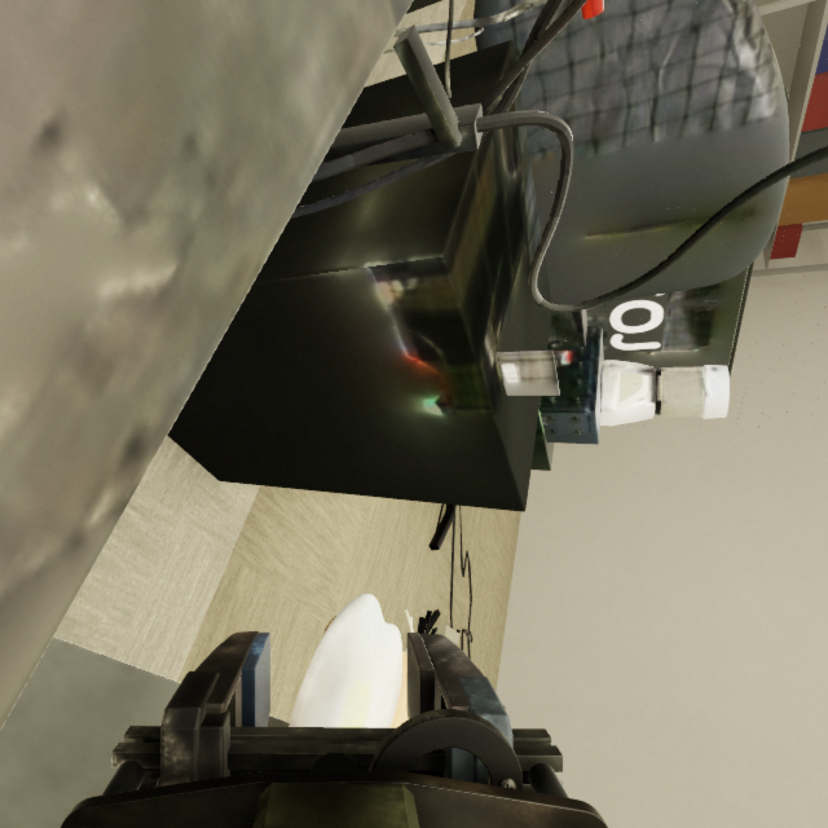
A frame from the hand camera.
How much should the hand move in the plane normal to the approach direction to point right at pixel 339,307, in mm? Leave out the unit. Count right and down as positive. [-2, -170]
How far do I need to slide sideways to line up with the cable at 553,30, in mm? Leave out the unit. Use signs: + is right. 85
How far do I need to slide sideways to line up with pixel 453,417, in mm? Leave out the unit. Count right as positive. 116
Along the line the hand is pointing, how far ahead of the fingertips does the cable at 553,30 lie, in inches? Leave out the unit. 1.9
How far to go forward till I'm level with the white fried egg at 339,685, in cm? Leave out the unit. 0.7
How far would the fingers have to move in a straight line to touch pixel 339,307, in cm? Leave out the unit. 34.6
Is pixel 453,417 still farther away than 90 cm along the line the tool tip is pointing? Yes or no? no
